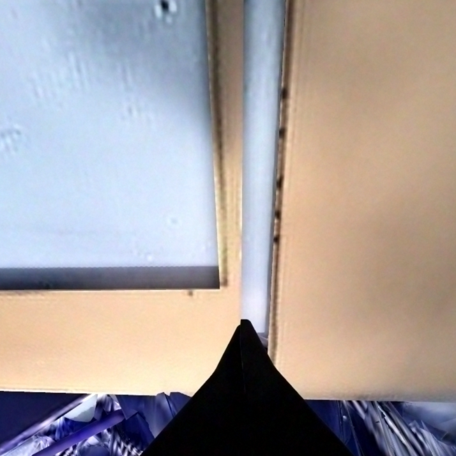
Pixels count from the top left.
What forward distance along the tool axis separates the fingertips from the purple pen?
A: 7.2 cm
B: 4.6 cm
A
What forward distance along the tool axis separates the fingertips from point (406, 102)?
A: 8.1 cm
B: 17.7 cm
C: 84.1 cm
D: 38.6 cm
A
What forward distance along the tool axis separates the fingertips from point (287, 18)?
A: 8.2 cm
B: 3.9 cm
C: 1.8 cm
A
